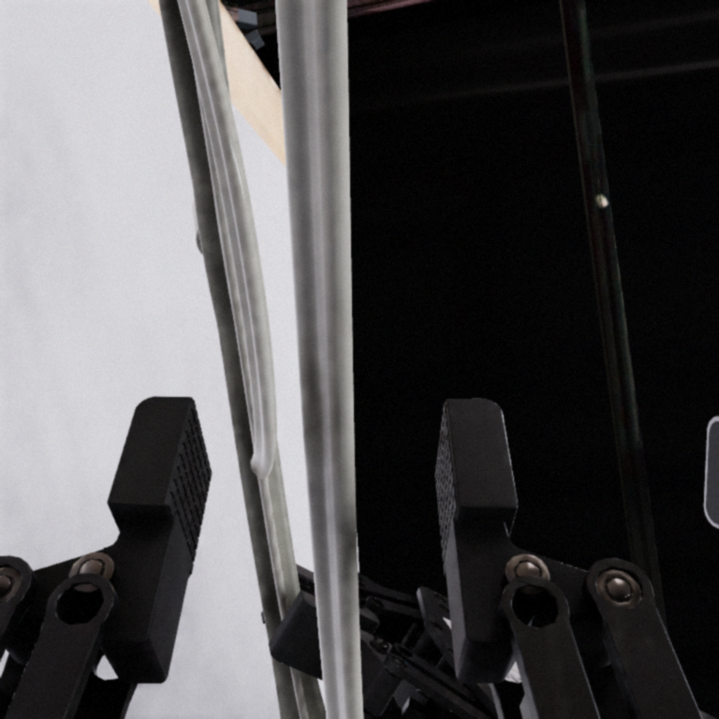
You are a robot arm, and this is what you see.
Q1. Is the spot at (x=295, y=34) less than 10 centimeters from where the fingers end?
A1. Yep.

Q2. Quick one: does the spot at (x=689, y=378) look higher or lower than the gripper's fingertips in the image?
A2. Higher.

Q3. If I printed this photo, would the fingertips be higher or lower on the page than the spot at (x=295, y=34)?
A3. Lower.

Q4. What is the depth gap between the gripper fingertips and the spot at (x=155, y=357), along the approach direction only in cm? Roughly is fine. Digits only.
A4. 17

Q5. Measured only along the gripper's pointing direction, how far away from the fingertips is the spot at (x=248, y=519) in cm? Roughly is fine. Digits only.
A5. 5

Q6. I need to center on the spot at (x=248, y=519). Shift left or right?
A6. left

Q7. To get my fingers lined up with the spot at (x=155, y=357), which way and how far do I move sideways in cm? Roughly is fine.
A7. left by 9

